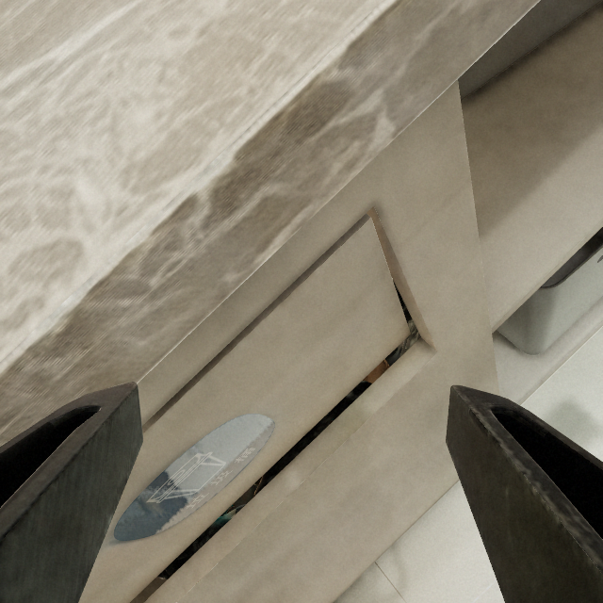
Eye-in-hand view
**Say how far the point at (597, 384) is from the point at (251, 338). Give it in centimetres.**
80.2 cm

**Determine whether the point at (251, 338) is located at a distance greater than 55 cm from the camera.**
no

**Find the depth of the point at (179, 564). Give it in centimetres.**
44.0 cm

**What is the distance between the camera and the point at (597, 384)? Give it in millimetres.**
858 mm

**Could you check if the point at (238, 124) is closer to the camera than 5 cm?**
no

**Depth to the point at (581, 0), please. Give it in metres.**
0.572 m

